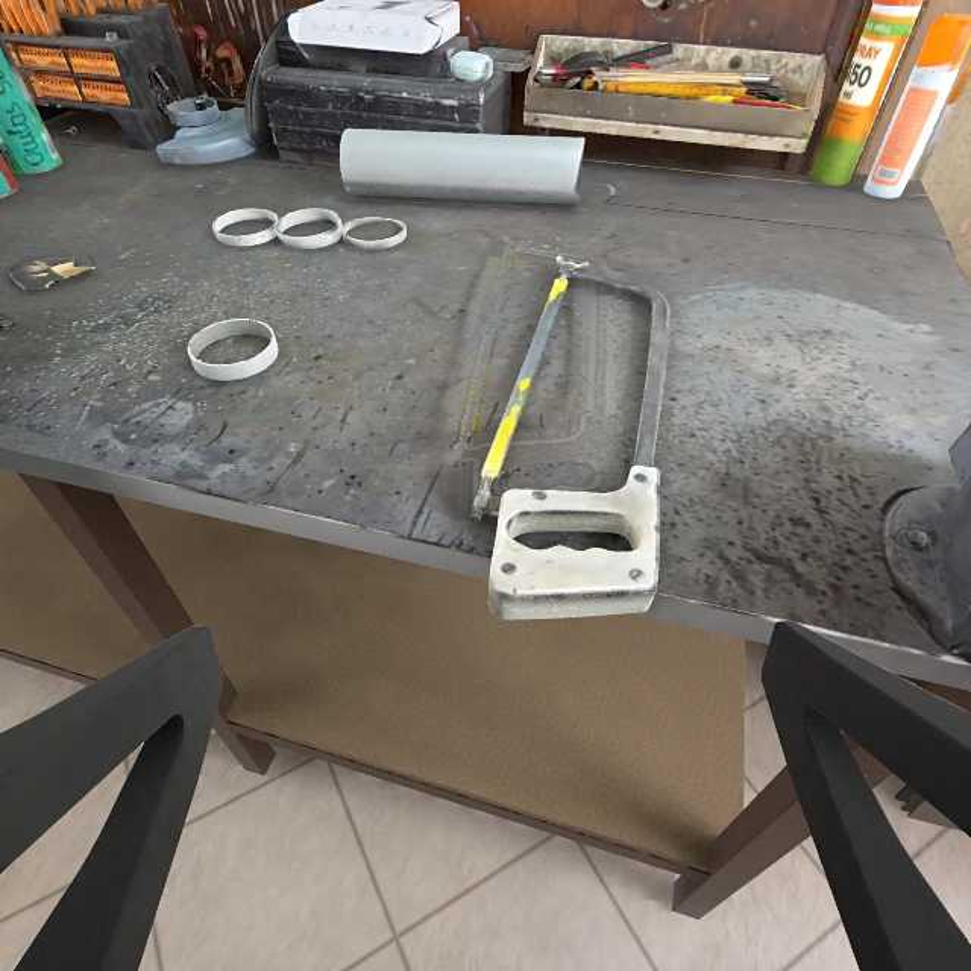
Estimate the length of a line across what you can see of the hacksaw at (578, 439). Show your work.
True size ≈ 12.2 cm
Edges: (494, 436), (655, 443)
Size in pixels = √((655 − 494)² + (443 − 436)²) = 161 px
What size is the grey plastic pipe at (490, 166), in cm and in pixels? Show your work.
True size ≈ 29.6 cm
Edges: (339, 160), (580, 171)
Size in pixels = √((580 − 339)² + (171 − 160)²) = 241 px
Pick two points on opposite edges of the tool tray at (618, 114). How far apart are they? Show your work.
True size ≈ 12.2 cm
Edges: (670, 139), (678, 44)
Size in pixels = √((678 − 670)² + (139 − 44)²) = 95 px
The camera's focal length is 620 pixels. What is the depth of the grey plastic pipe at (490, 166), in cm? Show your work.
Depth = focal length × true size / size in pixels = 620 × 29.6 / 241 = 76.1 cm
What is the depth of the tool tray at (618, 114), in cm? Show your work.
Depth = focal length × true size / size in pixels = 620 × 12.2 / 95 = 79.6 cm
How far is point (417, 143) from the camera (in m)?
0.76
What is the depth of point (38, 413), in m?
0.52
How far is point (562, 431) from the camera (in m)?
0.50
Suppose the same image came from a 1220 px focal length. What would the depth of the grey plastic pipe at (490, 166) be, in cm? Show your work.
Depth = focal length × true size / size in pixels = 1220 × 29.6 / 241 = 149.8 cm
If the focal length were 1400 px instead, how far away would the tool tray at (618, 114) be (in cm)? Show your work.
Depth = focal length × true size / size in pixels = 1400 × 12.2 / 95 = 179.8 cm
